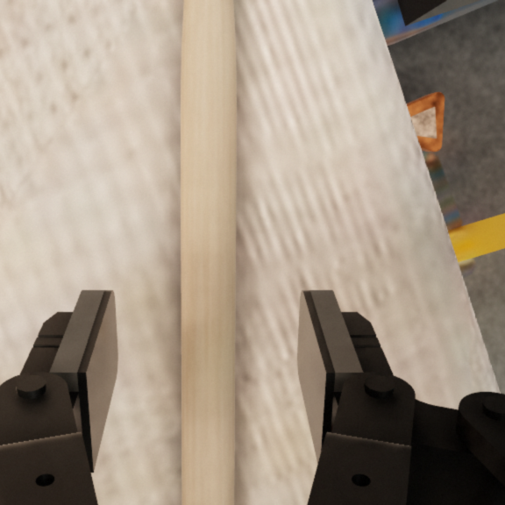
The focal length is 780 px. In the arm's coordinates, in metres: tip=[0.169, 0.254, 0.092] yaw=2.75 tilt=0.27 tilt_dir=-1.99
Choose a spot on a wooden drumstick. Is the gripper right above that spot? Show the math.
Wooden drumstick: at (212, 24)
Going straight down, the gripper lands at: (207, 288)
Offset right in the picture ≈ 0.002 m
Offset up in the picture ≈ 0.077 m
Picture right, in the arm's axes = (cos(yaw), sin(yaw)) = (cos(2.75), sin(2.75)) = (-0.924, 0.382)
Picture up, in the arm's axes = (-sin(yaw), cos(yaw)) = (-0.382, -0.924)
Move = offset right * picture right + offset up * picture up = 0.002 * (-0.924, 0.382) + 0.077 * (-0.382, -0.924) = (-0.031, -0.070) m
Goal = tip + move = (0.169, 0.254) + (-0.031, -0.070) = (0.138, 0.184) m
Length of the move = sqrt((-0.031)^2 + (-0.070)^2) = 0.077 m
Lined up (within 0.02 m)? 0.077 >= 0.02, so no
